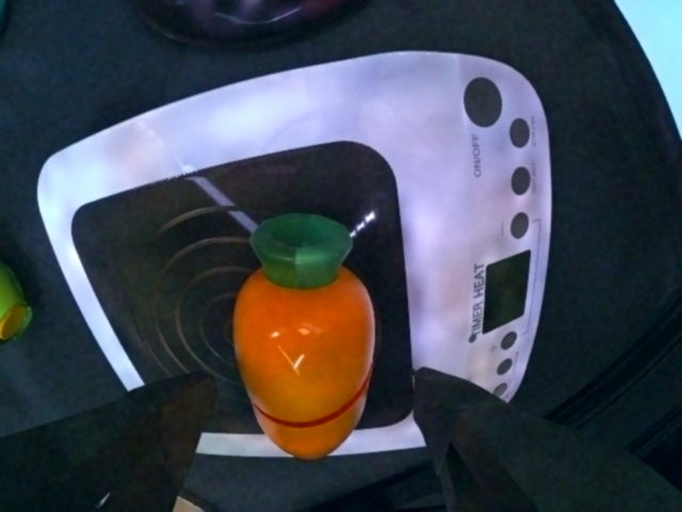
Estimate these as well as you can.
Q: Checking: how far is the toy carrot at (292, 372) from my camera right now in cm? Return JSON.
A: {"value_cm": 7}
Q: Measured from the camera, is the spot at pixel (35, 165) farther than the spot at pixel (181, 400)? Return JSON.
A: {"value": true}
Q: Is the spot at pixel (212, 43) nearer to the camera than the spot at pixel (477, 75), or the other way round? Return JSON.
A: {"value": "spot at pixel (477, 75)"}
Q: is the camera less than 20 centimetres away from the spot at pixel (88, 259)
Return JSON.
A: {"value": true}
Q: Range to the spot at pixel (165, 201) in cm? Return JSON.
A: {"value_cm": 9}
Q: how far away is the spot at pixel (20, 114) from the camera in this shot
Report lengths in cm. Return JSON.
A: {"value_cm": 11}
